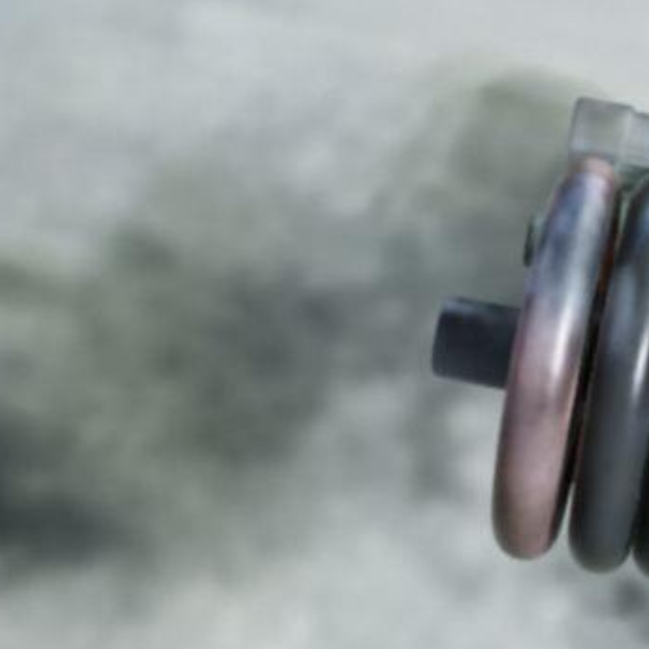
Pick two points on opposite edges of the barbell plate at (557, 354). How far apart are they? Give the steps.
Physical size ≈ 11.7 cm
Edges: (516, 558), (591, 158)
Size in the image = √((591 - 516)² + (558 - 158)²) = 407 px
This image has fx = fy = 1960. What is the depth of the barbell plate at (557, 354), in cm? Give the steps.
Distance from the camera = focal length · physical size / size in the image = 1960 · 11.7 / 407 = 56.3 cm
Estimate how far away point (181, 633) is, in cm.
157.1
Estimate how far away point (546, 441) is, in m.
0.533
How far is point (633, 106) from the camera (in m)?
1.692
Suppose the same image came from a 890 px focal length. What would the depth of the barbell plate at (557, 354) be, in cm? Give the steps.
Distance from the camera = focal length · physical size / size in the image = 890 · 11.7 / 407 = 25.6 cm
